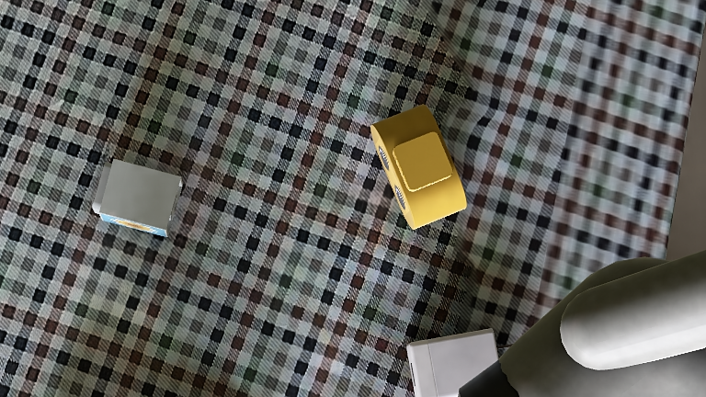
Q: ok so the spot at (439, 162) and the spot at (699, 70), which one is further away from the camera in this shot
Use a full sentence.
A: For the spot at (439, 162) versus the spot at (699, 70), the deeper object is the spot at (699, 70).
Q: Could you estimate how much farther the white toy brick at (151, 189) is from the camera than the spot at (677, 295)? Use a full sentence.
A: The white toy brick at (151, 189) is farther from the camera than the spot at (677, 295) by 347 millimeters.
Q: How much distance separates the camera from the yellow toy brick at (423, 170)? Use a full sentence.
A: Relative to the camera, the yellow toy brick at (423, 170) sits at a depth of 975 millimeters.
Q: The spot at (606, 328) is it farther from camera than the spot at (127, 185)?
A: Nope
Q: How distant is the yellow toy brick at (423, 170) from the white toy brick at (151, 189)? Use a full sentence.
A: The actual distance between the white toy brick at (151, 189) and the yellow toy brick at (423, 170) is close to 151 millimeters.
Q: What is the distance between the camera and the spot at (417, 211)? Use a full sentence.
A: The distance from the camera to the spot at (417, 211) is 980 millimeters.
Q: Camera distance of the spot at (547, 396)? Use a full sentence.
A: As far as I can tell, the spot at (547, 396) is 656 millimeters from the camera.
